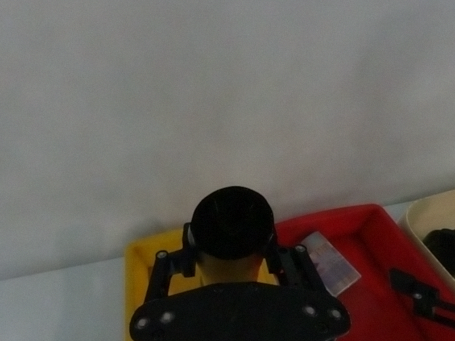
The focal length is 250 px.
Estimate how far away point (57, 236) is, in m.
0.332
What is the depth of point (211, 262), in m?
0.127
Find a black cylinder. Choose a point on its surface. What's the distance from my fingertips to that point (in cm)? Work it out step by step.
Where the fingertips would meet: pixel (229, 235), depth ≈ 16.4 cm
Black cylinder: pixel (220, 230), depth ≈ 12.9 cm
Forward = object depth - fingertip depth = 12.9 - 16.4 = -3.5 cm
Right of the fingertips ≈ -0.6 cm
Down from the fingertips ≈ -0.6 cm
Distance = √(forward² + right² + down²) = √((-3.5)² + (-0.6)² + (-0.6)²) = 3.6 cm
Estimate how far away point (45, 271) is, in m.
0.398
